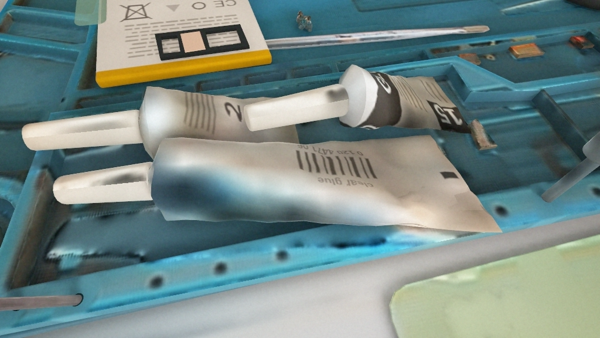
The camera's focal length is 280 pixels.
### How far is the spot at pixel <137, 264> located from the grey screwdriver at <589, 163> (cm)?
About 10.9 centimetres

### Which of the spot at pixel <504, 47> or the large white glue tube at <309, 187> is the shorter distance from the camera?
The large white glue tube at <309, 187>

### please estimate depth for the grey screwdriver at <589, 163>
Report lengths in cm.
About 6.5 centimetres

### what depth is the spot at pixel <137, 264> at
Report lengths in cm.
About 6.8 centimetres

